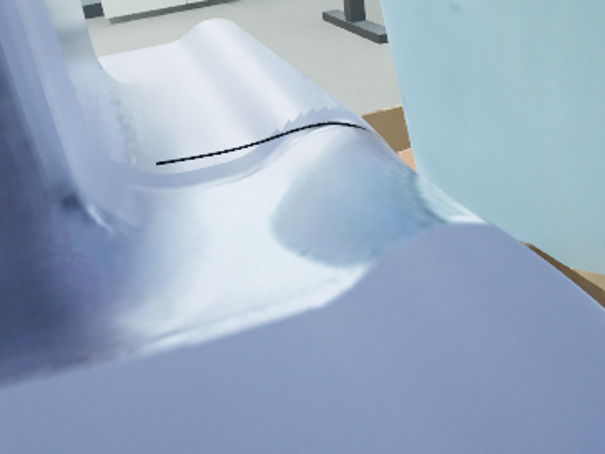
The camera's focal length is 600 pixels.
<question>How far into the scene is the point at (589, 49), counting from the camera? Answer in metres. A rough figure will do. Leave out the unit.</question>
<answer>0.17</answer>
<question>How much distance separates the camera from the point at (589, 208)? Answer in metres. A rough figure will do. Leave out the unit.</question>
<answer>0.23</answer>
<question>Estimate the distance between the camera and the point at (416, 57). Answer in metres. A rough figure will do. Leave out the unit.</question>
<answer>0.22</answer>
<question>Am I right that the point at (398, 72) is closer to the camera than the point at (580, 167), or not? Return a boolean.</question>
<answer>false</answer>
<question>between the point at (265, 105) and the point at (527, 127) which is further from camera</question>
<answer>point at (265, 105)</answer>
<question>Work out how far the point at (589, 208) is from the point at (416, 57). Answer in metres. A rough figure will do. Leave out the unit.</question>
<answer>0.09</answer>
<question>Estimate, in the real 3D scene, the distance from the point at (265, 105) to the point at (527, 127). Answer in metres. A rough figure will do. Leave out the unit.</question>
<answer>0.21</answer>
